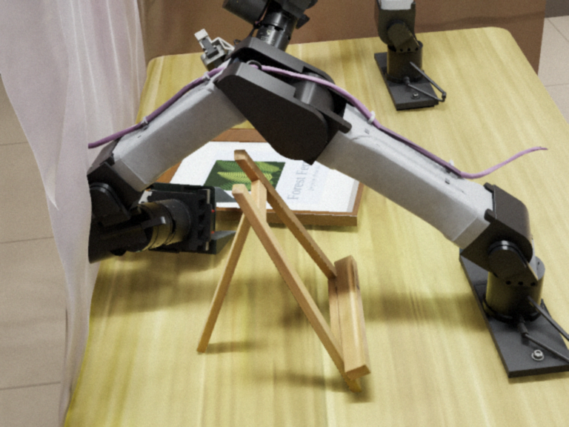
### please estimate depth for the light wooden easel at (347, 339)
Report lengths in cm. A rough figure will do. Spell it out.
ninety centimetres

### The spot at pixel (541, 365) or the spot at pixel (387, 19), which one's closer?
the spot at pixel (541, 365)

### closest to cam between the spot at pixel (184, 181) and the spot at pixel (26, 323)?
the spot at pixel (184, 181)

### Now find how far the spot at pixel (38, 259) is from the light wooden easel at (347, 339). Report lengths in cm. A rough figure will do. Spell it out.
one hundred sixty-five centimetres

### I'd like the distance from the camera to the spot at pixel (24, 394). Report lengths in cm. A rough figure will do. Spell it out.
one hundred ninety-four centimetres

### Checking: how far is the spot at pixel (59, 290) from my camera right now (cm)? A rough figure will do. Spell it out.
two hundred twenty-four centimetres

